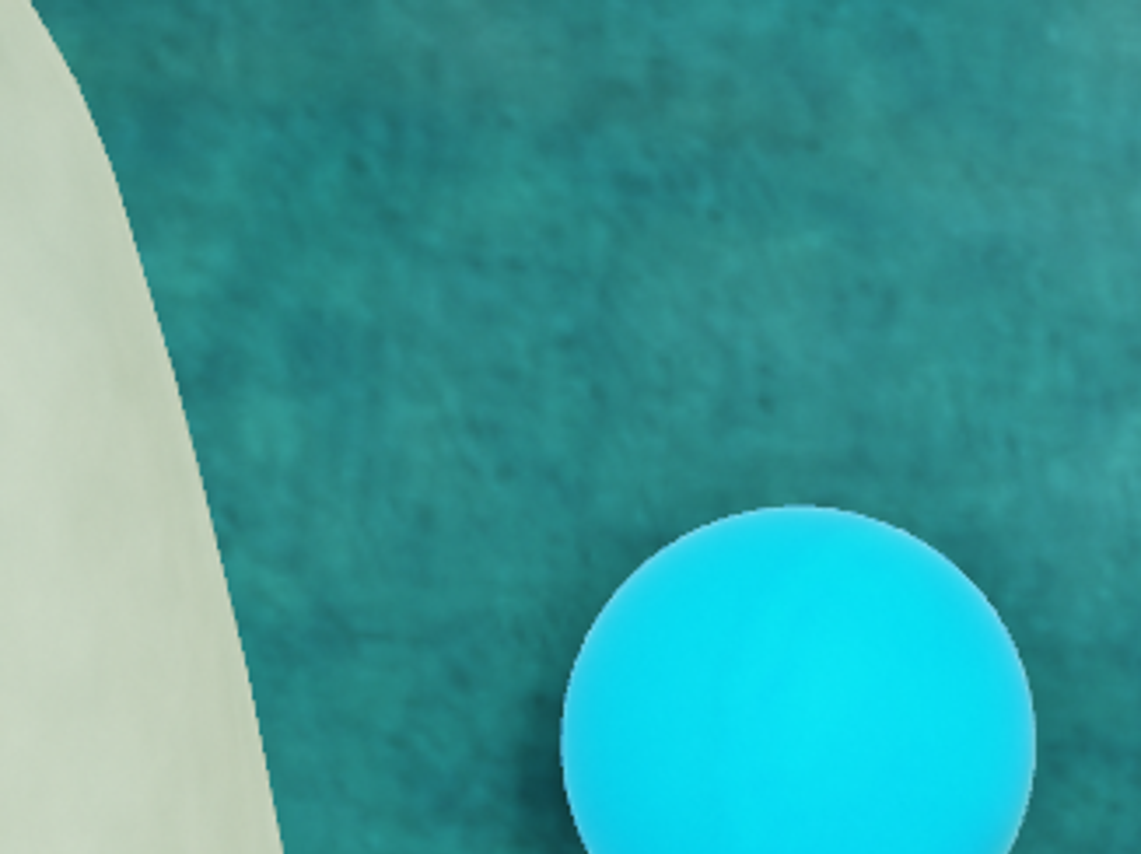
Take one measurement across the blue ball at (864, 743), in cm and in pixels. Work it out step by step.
Actual span ≈ 6.1 cm
Opposite edges: (564, 743), (1035, 743)
Apparent span = 1035 - 564 = 471 px
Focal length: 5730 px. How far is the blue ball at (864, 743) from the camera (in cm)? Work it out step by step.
Depth = focal length · actual span / apparent span = 5730 · 6.1 / 471 = 74.2 cm
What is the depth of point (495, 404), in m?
0.787
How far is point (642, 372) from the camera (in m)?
0.788
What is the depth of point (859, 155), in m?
0.793
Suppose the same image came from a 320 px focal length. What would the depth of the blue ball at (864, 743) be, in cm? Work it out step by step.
Depth = focal length · actual span / apparent span = 320 · 6.1 / 471 = 4.1 cm
